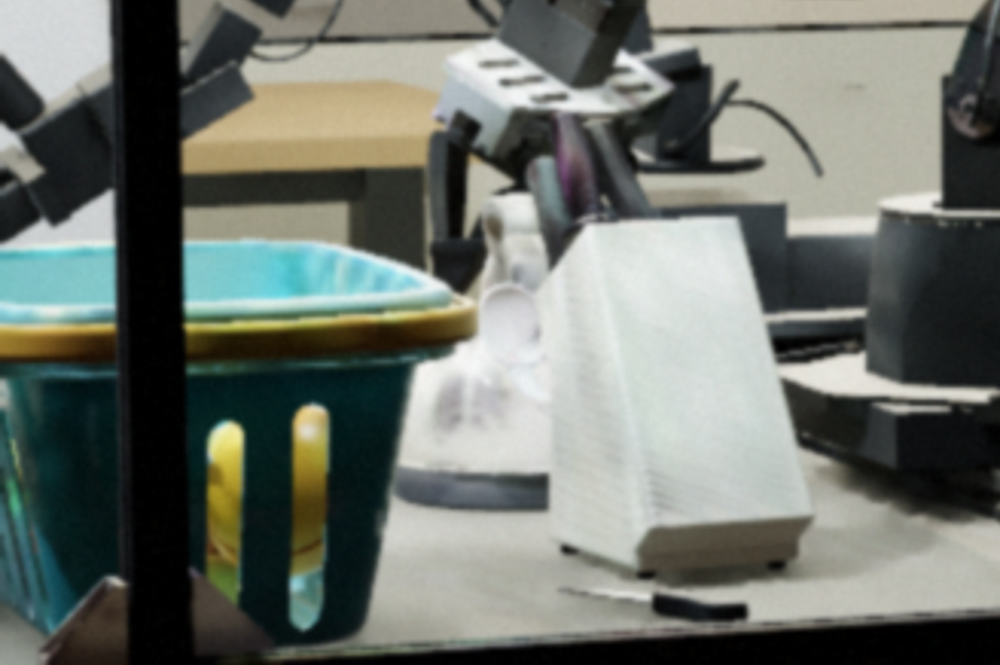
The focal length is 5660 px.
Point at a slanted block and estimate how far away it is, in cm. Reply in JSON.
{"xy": [638, 343], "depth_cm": 221.9}
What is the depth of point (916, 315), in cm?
241.0
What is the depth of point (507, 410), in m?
2.39
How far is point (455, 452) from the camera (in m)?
2.39
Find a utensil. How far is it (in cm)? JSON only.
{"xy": [666, 602], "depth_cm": 210.6}
